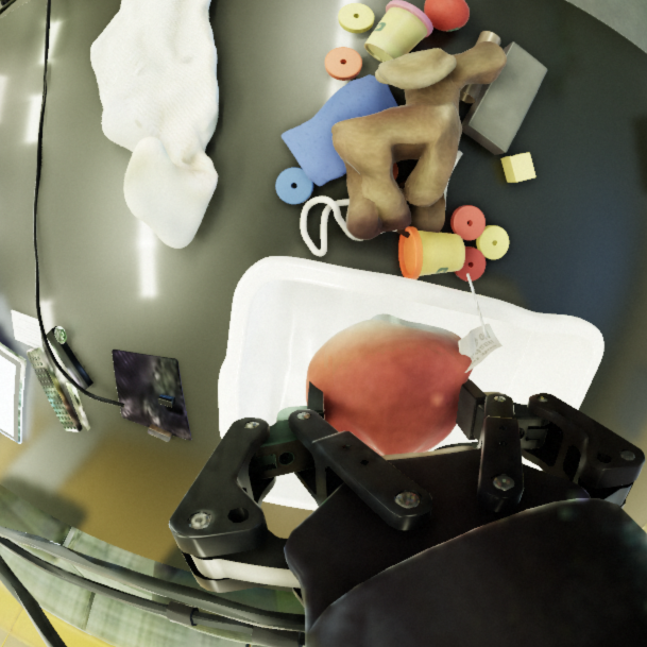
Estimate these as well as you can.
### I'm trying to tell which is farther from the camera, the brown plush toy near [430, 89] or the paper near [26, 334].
paper

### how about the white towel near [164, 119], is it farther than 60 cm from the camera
No

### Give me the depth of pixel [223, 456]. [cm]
9.3

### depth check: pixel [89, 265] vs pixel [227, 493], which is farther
pixel [89, 265]

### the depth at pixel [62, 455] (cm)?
49.6

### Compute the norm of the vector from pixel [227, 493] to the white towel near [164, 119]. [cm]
31.5

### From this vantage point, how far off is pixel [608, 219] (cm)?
29.6

